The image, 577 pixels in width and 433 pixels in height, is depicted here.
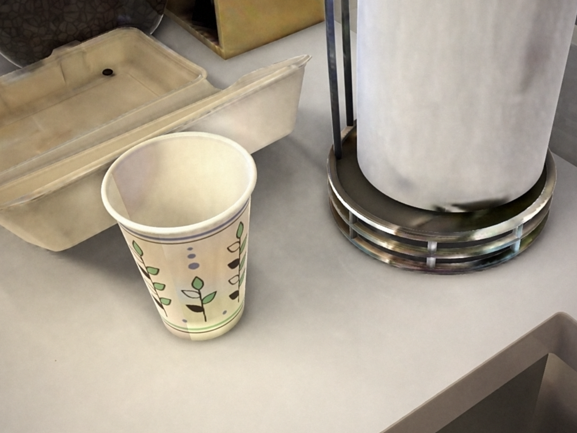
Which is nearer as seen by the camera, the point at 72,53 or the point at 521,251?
the point at 521,251

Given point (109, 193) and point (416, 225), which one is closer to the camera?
point (109, 193)

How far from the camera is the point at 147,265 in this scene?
0.445 metres

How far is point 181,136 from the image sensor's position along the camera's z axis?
472 millimetres

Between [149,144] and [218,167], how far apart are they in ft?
0.148

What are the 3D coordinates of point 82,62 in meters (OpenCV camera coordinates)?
(-0.199, -0.148, 0.736)

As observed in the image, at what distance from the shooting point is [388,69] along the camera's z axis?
465 millimetres

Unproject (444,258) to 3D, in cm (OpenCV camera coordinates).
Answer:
(10.5, 2.8, 51.4)

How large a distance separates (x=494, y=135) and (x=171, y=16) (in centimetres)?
46.2

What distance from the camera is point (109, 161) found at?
0.462m

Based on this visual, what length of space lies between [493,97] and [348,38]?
134 millimetres

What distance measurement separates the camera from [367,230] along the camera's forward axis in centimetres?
53.1

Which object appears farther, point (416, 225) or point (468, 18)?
point (416, 225)

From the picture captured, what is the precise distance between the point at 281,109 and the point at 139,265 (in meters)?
0.159

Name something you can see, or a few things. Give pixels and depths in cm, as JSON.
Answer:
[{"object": "paper towel roll", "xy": [432, 148], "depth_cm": 48.2}, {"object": "paper cup", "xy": [194, 222], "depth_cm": 50.9}]

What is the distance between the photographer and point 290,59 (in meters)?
0.570

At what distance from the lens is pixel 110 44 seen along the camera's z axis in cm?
74.6

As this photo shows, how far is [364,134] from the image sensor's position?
0.526 m
